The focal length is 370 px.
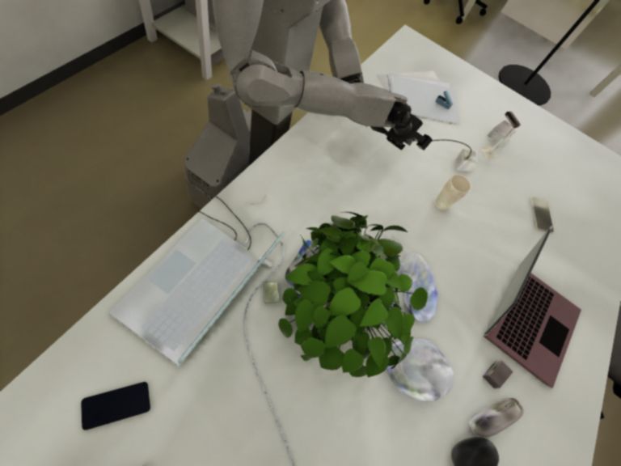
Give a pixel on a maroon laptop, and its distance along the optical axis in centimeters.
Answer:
[516, 326], 118.2 centimeters

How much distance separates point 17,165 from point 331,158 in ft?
5.57

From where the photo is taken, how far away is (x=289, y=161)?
1337 mm

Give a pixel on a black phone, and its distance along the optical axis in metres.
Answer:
(106, 401), 0.897 metres

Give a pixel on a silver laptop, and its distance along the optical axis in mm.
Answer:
(199,294), 1040 mm

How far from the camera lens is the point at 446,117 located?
1585 millimetres

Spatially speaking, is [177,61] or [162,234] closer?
[162,234]

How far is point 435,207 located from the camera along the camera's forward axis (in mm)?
1363

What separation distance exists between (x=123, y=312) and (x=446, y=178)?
1.20 metres

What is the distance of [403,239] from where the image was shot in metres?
1.27

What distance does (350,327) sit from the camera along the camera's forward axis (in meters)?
0.83

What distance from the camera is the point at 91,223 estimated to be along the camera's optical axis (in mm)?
1861

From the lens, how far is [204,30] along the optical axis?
2142 millimetres

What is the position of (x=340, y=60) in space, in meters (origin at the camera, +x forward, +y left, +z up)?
(1.246, -0.102, 0.581)

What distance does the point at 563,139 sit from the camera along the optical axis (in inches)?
65.89

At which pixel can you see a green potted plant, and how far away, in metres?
(337, 292), 0.854 metres

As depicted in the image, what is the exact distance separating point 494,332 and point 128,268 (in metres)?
1.59

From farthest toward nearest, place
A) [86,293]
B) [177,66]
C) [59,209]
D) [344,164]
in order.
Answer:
[177,66]
[59,209]
[86,293]
[344,164]

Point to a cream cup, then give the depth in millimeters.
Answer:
(445,198), 1302 millimeters

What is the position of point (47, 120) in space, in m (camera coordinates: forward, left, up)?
(2.083, 1.480, 0.634)

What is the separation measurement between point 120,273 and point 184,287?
0.92 metres
